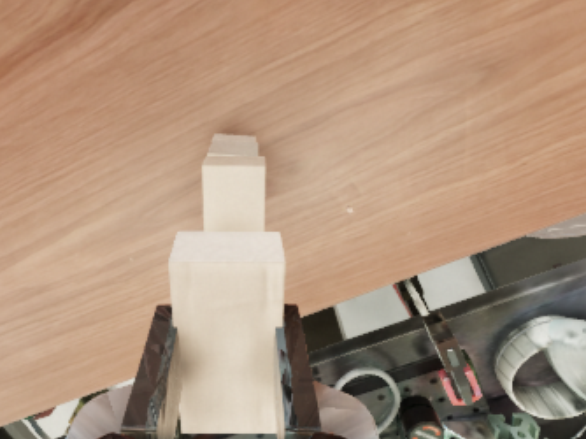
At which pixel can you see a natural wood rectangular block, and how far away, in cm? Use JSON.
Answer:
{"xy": [228, 304], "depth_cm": 9.9}

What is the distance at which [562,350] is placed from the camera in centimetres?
36.9

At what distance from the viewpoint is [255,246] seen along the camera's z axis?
99 millimetres

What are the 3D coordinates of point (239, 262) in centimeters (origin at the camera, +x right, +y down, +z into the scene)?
(-1.6, 0.9, 9.3)

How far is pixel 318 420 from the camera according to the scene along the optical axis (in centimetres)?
8.4

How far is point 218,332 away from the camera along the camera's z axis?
0.103 m

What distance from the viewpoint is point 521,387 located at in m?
0.432

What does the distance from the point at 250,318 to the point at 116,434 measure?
1.52 inches

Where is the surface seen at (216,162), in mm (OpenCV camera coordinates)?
(-39, -28, 166)

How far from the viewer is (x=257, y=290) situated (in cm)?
9.8

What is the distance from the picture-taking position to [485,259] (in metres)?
1.083

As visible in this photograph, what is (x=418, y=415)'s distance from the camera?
392 millimetres
